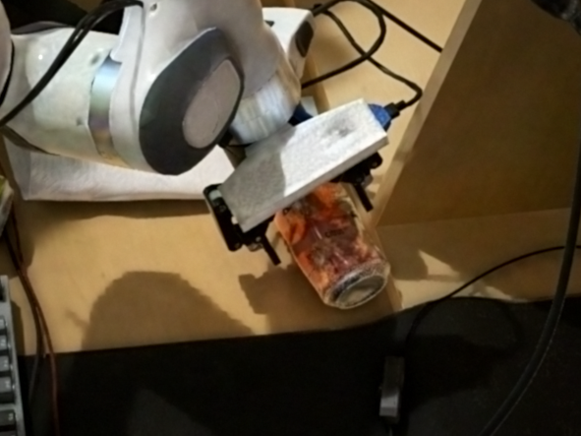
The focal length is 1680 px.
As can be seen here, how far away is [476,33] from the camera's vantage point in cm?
131.1

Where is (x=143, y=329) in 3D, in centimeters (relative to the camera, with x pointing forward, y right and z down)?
(141.8, -12.4, 9.4)

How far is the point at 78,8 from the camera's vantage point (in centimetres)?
157.0

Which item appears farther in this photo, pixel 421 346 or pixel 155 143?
pixel 421 346

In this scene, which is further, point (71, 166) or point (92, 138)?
point (71, 166)

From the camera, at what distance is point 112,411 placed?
1.361 metres

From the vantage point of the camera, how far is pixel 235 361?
1415mm

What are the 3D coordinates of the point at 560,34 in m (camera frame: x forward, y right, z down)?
(1.343, 0.216, -0.146)

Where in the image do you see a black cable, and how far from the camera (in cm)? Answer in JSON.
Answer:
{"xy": [429, 41], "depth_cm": 149.4}

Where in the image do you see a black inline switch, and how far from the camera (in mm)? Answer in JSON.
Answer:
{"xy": [387, 398], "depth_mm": 1400}

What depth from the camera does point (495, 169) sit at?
148.7cm

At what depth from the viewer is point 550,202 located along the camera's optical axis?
5.124ft

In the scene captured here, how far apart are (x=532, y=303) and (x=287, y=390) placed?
24.5cm

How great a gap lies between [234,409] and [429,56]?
45.2 cm

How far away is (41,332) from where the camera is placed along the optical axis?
4.572 feet

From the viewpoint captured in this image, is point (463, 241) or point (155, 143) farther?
point (463, 241)

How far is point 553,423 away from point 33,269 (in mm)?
461

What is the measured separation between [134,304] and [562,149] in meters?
0.402

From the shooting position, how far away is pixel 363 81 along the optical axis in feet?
5.293
